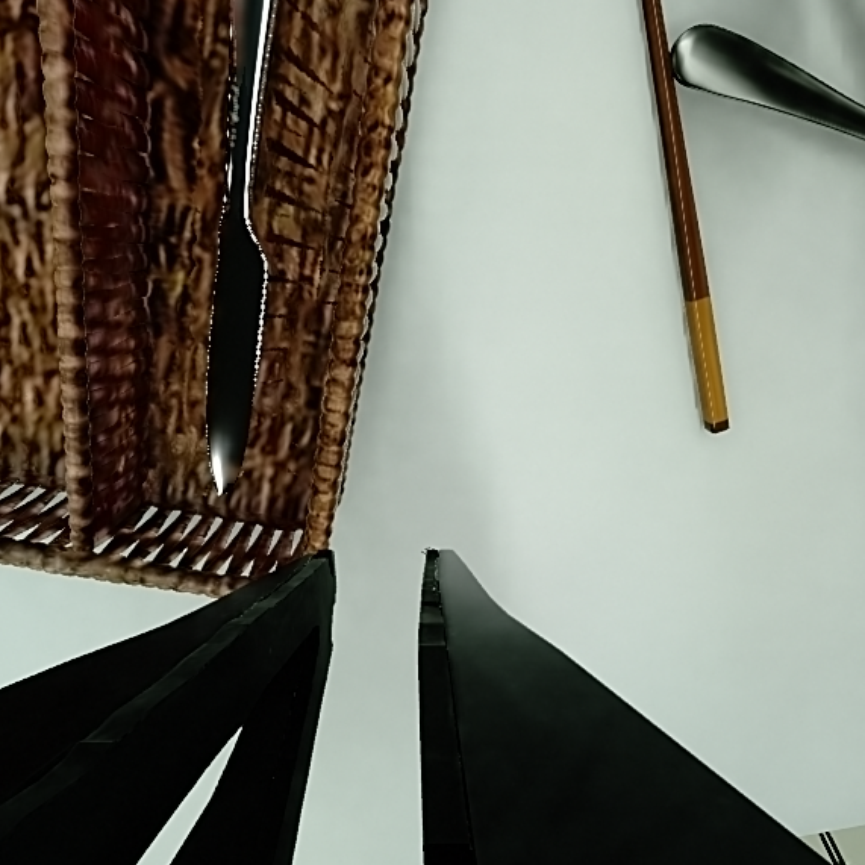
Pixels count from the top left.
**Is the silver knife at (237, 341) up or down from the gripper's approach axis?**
up

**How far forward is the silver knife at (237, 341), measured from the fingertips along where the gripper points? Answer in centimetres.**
10.0 centimetres

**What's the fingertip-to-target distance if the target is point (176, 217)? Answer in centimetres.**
14.8 centimetres

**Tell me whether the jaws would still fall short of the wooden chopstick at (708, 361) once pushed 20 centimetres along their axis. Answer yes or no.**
no

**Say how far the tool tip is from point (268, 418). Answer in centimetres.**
11.9 centimetres

